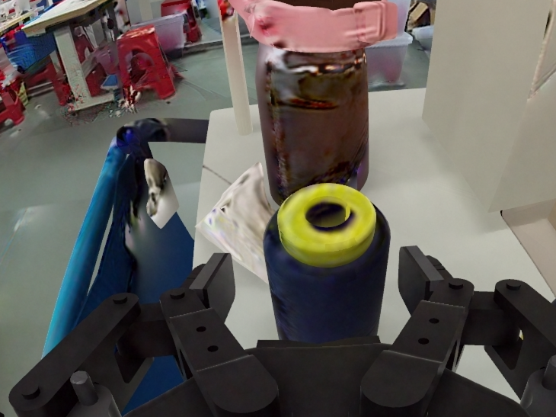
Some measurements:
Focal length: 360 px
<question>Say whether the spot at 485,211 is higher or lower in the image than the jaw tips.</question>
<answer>higher</answer>
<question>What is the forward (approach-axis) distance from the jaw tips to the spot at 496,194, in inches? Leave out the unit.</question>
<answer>2.8</answer>
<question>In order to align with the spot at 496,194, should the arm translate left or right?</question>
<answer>right</answer>
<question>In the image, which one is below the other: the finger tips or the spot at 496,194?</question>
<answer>the finger tips</answer>
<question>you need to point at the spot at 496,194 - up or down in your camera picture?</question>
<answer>up</answer>
